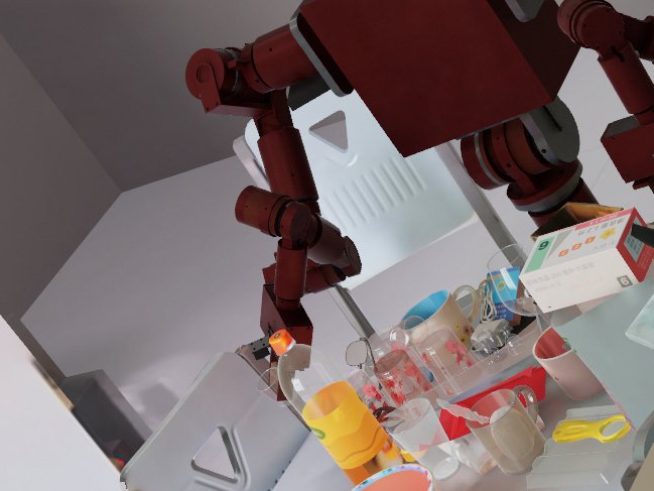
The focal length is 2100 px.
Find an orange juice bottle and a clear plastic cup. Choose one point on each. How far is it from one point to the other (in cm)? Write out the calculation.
Orange juice bottle: pixel (320, 379), depth: about 301.1 cm
Clear plastic cup: pixel (413, 425), depth: about 293.3 cm
Gap across the image: about 13.7 cm
Depth gap = 301.1 - 293.3 = 7.8 cm
Straight-line distance = sqrt(gap across the image^2 + depth gap^2) = sqrt(13.7^2 + 7.8^2) = 15.8 cm
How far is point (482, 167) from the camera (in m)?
3.292
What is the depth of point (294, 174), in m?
3.423
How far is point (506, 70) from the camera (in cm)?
312.3
